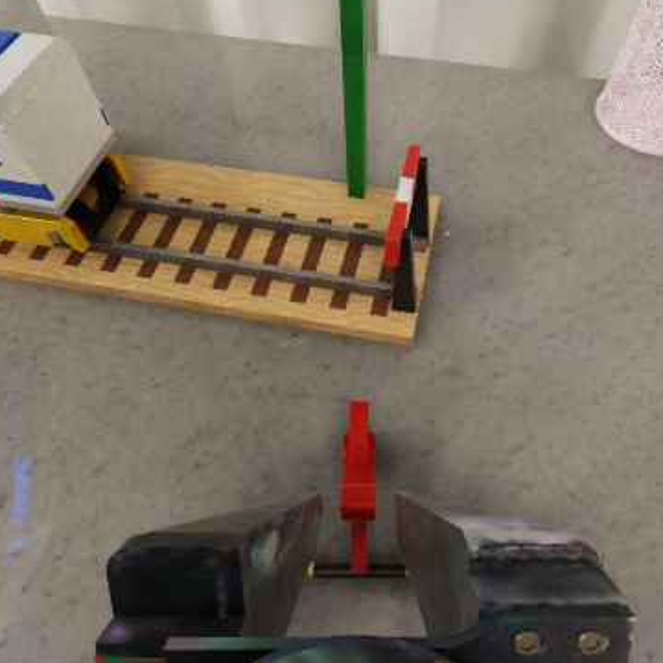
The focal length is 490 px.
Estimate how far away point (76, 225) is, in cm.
25.3
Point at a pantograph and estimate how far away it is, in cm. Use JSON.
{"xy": [361, 470], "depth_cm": 19.1}
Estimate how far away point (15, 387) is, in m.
0.25
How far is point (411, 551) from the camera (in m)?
0.15
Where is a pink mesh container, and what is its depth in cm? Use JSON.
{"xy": [662, 115], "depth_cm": 34.1}
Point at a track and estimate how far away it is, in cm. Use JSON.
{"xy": [267, 269], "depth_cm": 26.0}
